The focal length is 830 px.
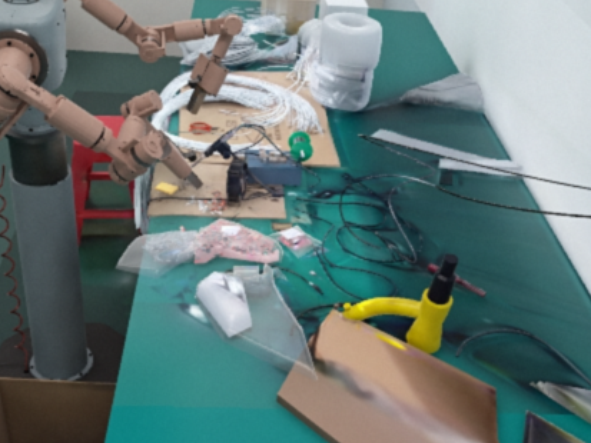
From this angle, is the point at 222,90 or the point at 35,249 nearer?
the point at 35,249

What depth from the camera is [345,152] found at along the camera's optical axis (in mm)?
2869

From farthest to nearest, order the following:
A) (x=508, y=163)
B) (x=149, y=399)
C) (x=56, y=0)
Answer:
(x=508, y=163)
(x=56, y=0)
(x=149, y=399)

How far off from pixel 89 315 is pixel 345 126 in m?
1.22

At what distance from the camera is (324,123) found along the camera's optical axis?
3.01 meters

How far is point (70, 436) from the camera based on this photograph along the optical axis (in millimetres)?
2410

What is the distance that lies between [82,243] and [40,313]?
0.95 metres

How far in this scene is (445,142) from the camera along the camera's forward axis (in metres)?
2.99

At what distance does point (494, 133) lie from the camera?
10.121 ft

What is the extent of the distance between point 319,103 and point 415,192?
0.66 metres

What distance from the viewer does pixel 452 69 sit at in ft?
11.76

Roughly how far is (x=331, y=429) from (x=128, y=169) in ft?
2.66

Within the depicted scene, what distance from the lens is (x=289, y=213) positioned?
98.85 inches

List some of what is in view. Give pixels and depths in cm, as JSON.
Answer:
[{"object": "loose wrapping", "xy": [457, 97], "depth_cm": 323.6}, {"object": "work board", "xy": [255, 206], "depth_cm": 251.5}, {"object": "cardboard sheet", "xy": [377, 389], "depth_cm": 186.7}, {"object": "clear plastic bag", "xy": [248, 329], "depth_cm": 197.8}]

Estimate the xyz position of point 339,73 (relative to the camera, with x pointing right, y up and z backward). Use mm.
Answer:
(164, 545, -3058)

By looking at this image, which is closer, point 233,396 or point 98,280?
point 233,396

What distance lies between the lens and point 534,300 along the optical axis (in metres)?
2.24

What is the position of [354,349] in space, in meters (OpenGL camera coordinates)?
(0.141, -0.307, -1.976)
